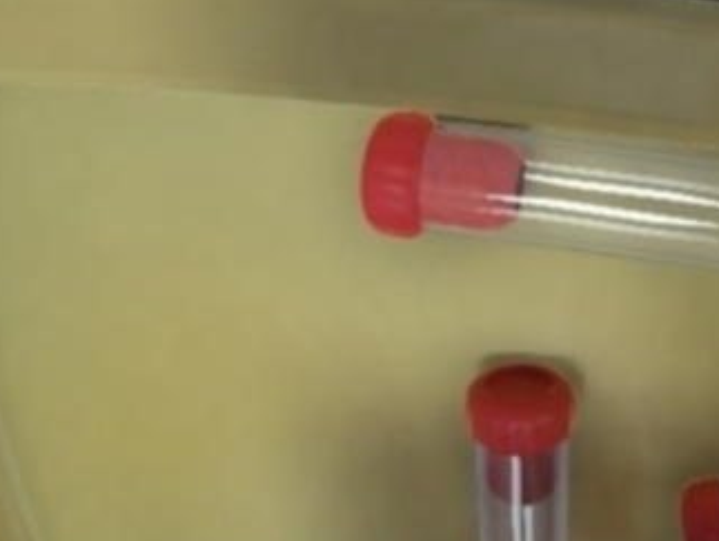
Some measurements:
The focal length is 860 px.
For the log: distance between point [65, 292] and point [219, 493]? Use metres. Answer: 0.039
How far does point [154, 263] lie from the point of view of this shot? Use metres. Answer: 0.119
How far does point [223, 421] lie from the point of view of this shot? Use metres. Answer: 0.127
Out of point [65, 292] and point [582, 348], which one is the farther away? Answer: point [65, 292]
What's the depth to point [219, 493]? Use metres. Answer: 0.135
